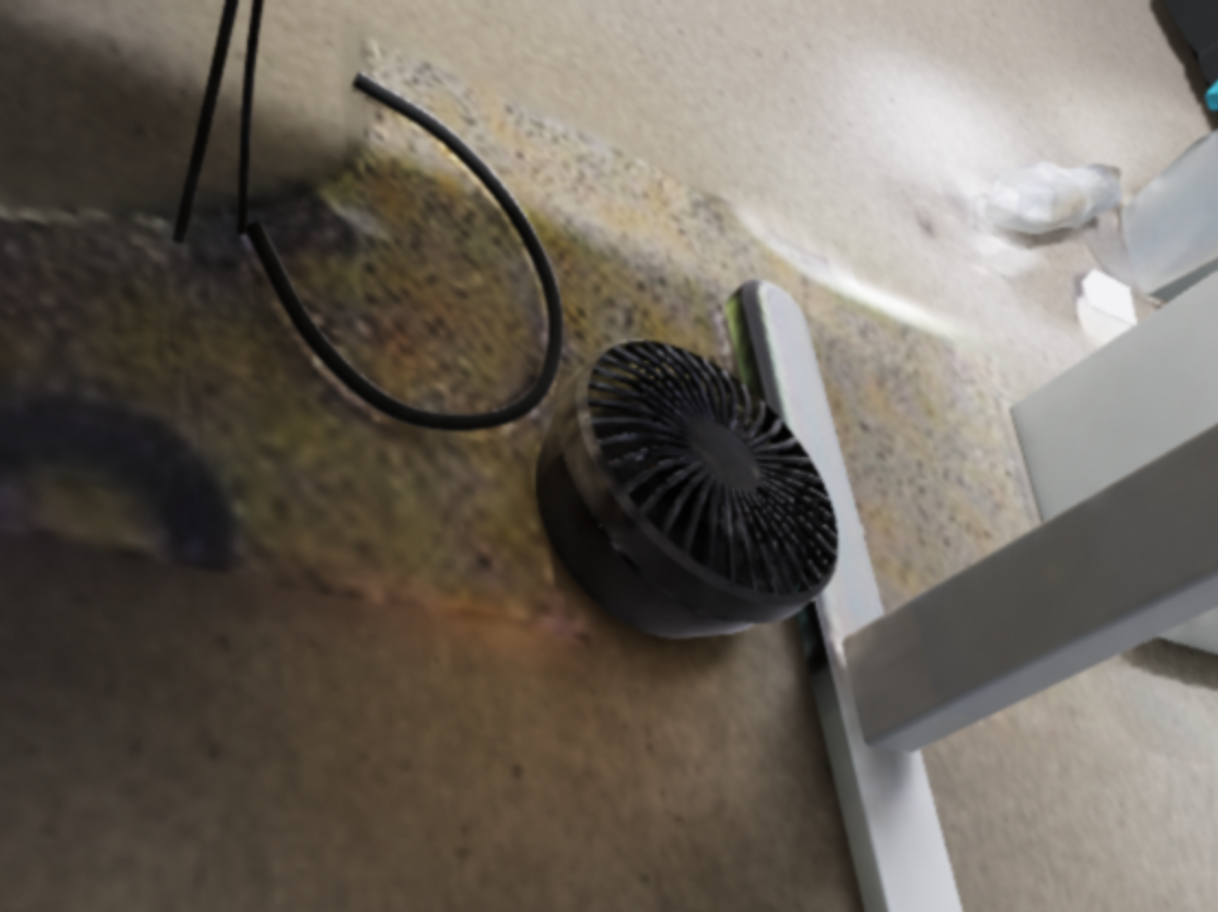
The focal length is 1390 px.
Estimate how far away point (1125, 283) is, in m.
1.672
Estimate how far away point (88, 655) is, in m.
0.641
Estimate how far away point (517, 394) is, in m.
0.906
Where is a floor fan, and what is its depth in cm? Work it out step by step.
Location: (635, 469)
Edge pixels: (564, 387), (791, 614)
Span in the image = sqrt((791 - 564)^2 + (614 - 387)^2) = 321 px
Actual span ≈ 19.3 cm
Depth = focal length * actual span / span in the image = 1390 * 19.3 / 321 = 83.6 cm
